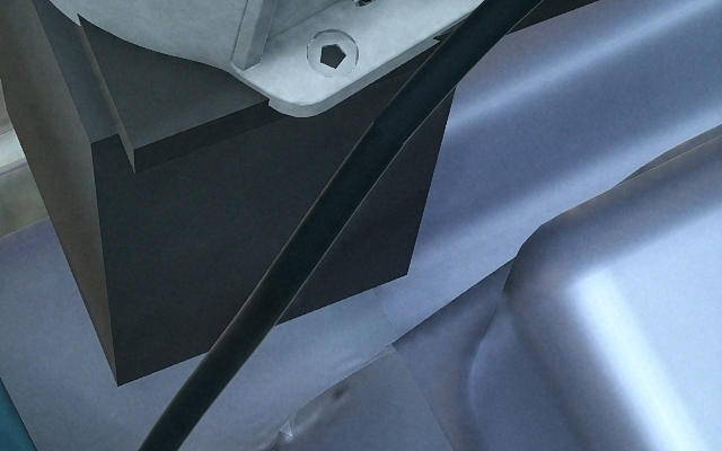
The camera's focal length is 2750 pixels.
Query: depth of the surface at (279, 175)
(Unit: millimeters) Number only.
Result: 1024
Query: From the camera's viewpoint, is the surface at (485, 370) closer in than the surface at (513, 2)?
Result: no
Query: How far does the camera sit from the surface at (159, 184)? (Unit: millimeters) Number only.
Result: 976
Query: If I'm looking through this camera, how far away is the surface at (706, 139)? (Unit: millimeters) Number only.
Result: 979
